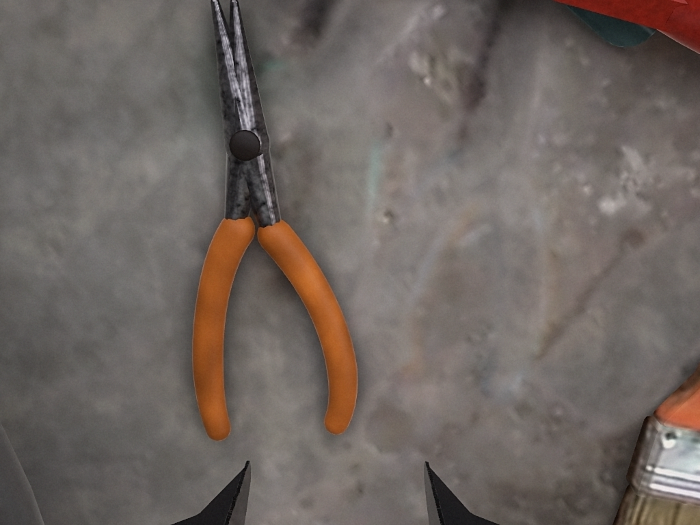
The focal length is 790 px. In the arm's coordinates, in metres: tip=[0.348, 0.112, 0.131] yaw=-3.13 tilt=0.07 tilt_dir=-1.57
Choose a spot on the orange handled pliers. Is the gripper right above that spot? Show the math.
Orange handled pliers: pixel (240, 104)
Where the gripper would land: (342, 314)
Offset right in the picture ≈ -0.034 m
Offset up in the picture ≈ 0.078 m
Picture right, in the arm's axes = (cos(yaw), sin(yaw)) = (cos(-3.13), sin(-3.13)) = (-1.000, -0.012)
Picture up, in the arm's axes = (-sin(yaw), cos(yaw)) = (0.012, -1.000)
Move = offset right · picture right + offset up · picture up = -0.034 · (-1.000, -0.012) + 0.078 · (0.012, -1.000) = (0.035, -0.078) m
Goal = tip + move = (0.348, 0.112) + (0.035, -0.078) = (0.383, 0.034) m
Distance to move = √(0.035² + (-0.078)²) = 0.085 m
Lined up (within 0.02 m)? 0.085 ≥ 0.02, so no
